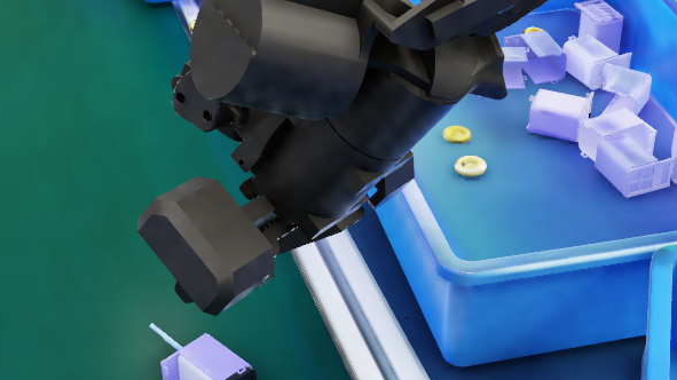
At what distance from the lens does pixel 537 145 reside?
1008 millimetres

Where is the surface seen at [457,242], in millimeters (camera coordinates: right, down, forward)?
(82, 36, 913)

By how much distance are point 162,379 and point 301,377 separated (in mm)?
87

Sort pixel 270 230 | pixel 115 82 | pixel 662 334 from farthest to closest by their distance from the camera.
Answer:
1. pixel 115 82
2. pixel 662 334
3. pixel 270 230

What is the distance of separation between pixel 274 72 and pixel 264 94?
1.3 cm

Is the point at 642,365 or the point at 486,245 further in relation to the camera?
the point at 486,245

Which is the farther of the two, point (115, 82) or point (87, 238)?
point (115, 82)

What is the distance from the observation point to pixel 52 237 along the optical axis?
928 mm

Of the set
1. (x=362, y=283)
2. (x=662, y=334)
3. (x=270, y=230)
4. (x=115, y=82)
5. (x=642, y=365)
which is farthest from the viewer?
(x=115, y=82)

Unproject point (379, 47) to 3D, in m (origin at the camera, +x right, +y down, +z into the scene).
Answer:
(0.019, -0.066, 0.605)

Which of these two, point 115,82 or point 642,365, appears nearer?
point 642,365

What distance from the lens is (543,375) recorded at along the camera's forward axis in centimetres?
81.4

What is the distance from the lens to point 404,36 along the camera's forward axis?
1.892 feet

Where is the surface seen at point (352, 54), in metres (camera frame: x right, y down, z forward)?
(0.006, -0.061, 0.587)

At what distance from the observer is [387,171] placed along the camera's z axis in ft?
2.158

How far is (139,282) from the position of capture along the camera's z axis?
2.918 ft

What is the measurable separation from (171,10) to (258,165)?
556 millimetres

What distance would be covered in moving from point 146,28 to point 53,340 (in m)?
0.408

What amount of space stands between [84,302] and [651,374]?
377 millimetres

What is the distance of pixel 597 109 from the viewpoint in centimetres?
104.9

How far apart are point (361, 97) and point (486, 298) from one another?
0.210 metres

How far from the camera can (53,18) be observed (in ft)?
3.890

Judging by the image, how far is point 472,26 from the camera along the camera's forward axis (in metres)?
0.591
